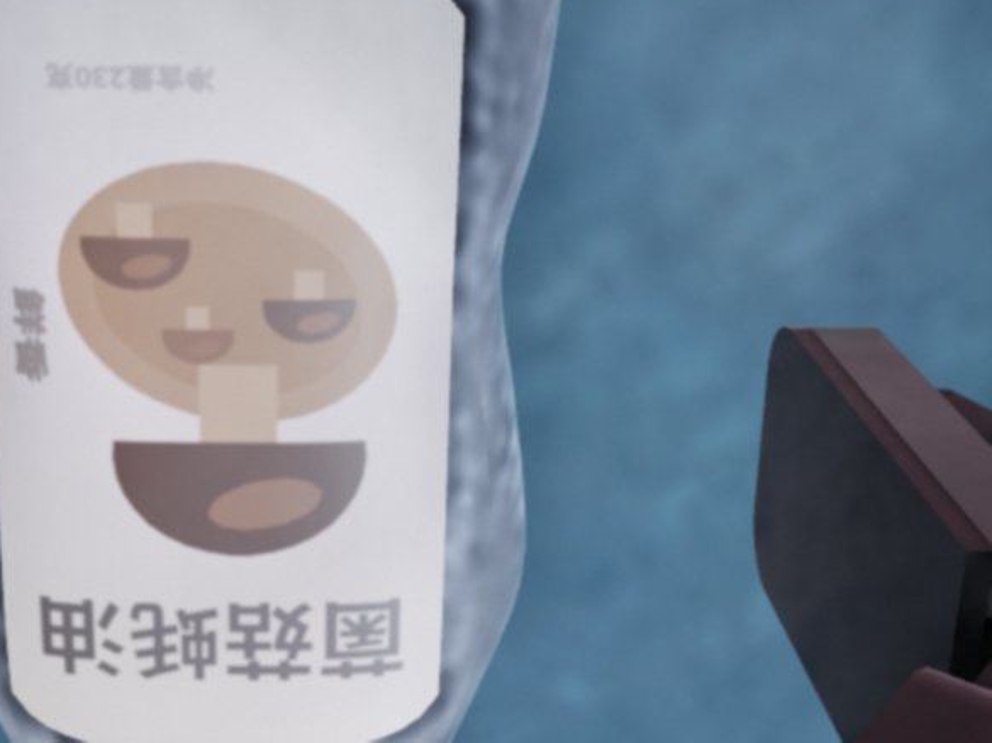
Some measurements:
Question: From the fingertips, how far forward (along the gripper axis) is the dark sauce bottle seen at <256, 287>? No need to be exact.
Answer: The remaining forward travel before the fingers are even with the dark sauce bottle seen at <256, 287> is 1 inch.

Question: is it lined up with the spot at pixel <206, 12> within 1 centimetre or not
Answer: no

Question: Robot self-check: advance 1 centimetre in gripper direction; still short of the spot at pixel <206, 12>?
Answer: yes

